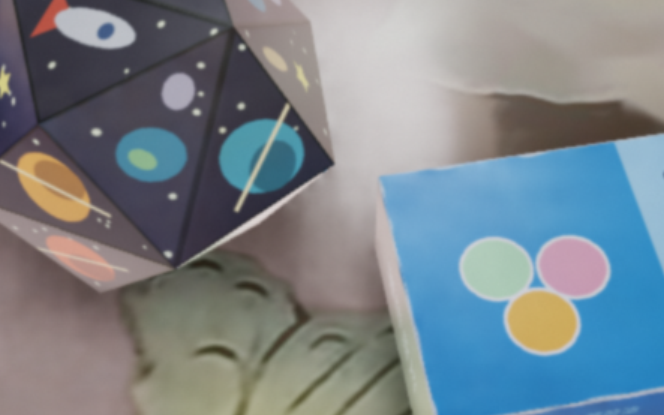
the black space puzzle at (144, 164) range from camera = 19.2 centimeters
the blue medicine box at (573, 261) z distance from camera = 20.6 centimeters
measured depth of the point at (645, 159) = 21.8 centimeters
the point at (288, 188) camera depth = 20.8 centimeters
